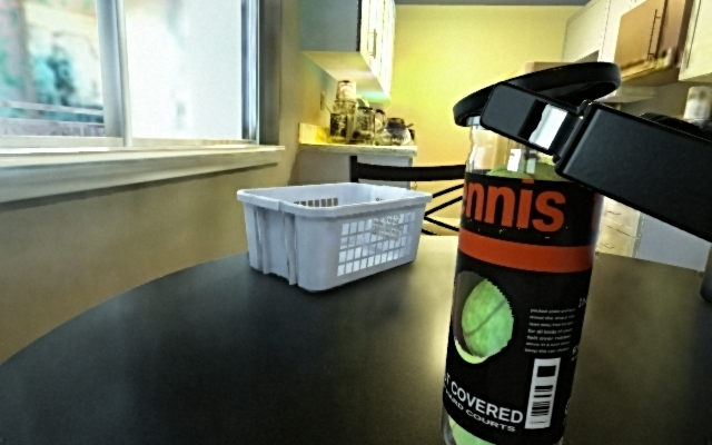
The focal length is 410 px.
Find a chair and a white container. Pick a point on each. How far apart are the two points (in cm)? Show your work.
Chair: at (452, 172), depth ≈ 142.9 cm
White container: at (294, 237), depth ≈ 54.9 cm
Gap across the image ≈ 46.1 cm
Depth gap = 142.9 - 54.9 = 88.0 cm
Straight-line distance = √(gap across the image² + depth gap²) = √(46.1² + 88.0²) = 99.3 cm
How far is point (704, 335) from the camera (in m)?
0.476
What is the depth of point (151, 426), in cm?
28.6
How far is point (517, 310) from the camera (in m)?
0.206
